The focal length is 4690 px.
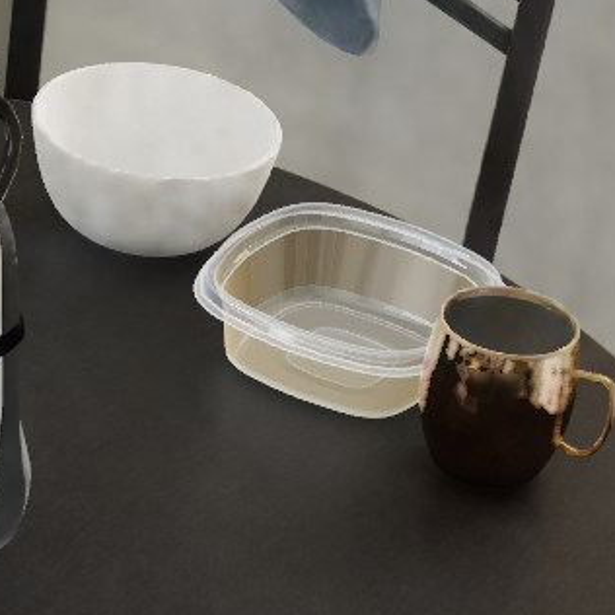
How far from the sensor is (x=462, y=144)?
157.91 inches

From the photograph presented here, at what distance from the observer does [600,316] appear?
4004mm

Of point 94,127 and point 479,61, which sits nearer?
point 94,127

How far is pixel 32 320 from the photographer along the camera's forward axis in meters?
2.949

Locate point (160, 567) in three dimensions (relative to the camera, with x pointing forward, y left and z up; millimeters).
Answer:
(2720, 85, -151)

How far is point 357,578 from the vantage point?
273.7cm

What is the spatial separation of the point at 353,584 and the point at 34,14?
1.091 meters

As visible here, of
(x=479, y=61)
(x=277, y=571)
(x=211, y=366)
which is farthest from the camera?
(x=479, y=61)

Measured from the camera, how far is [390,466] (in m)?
2.852

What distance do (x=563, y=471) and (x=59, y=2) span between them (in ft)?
4.614

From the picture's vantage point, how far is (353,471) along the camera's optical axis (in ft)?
9.319

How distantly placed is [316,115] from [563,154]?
0.242 m

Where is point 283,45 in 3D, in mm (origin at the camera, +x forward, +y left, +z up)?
(4068, 21, 227)

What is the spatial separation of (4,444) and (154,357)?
0.649 metres

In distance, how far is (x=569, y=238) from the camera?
3.990m

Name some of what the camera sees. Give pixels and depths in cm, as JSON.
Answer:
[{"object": "empty clear plastic container", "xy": [257, 279], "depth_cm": 297.5}, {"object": "copper mug", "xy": [489, 362], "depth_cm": 278.6}, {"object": "white bowl", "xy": [148, 168], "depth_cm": 311.0}]

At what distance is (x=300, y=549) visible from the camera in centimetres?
275.6

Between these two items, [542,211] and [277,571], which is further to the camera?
[542,211]
